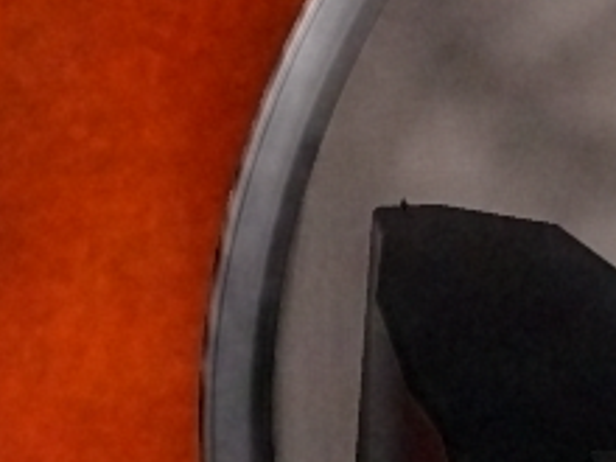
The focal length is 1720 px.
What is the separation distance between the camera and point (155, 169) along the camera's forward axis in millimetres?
124

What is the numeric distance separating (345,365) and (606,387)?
0.047 meters

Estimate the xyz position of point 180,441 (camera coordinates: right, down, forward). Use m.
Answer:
(-0.010, 0.016, 0.131)

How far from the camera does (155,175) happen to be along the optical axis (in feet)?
0.407

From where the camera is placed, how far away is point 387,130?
12.5 centimetres

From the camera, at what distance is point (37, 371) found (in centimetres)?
12.5

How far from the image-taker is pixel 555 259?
98 millimetres

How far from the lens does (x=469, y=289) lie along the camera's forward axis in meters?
0.092

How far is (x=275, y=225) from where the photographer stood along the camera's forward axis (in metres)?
0.095

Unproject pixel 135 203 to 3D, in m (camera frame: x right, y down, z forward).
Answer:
(-0.012, -0.002, 0.124)

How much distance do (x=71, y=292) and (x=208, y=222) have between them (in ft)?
0.037

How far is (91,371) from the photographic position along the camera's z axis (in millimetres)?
127

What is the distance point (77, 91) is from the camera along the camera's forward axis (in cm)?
12.0

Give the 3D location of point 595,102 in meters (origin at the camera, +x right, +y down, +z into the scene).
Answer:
(0.022, -0.010, 0.135)
